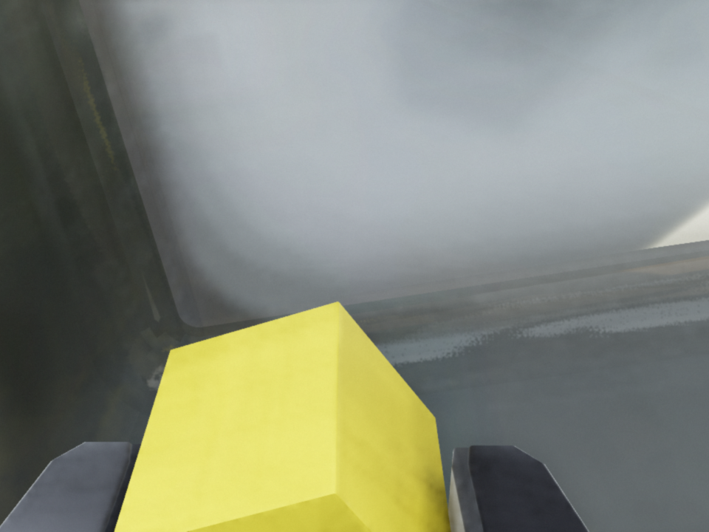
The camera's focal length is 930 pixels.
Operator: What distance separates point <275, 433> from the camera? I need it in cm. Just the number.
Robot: 10.6
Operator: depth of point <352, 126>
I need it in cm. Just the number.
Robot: 18.9
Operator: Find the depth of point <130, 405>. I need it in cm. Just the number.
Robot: 20.5
